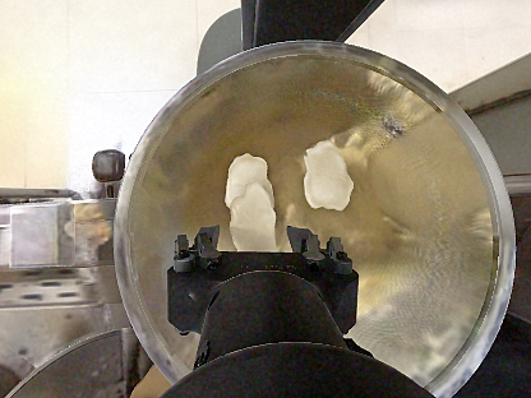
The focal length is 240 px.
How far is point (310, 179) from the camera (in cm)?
25.7
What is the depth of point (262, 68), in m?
0.192
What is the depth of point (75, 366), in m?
0.272
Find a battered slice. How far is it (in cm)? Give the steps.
Location: (259, 237)
Edges: (231, 216), (275, 216)
Apparent size = 275 - 231 = 44 px
Real size ≈ 4.5 cm
Depth = focal length * real size / apparent size = 240 * 4.5 / 44 = 24.5 cm
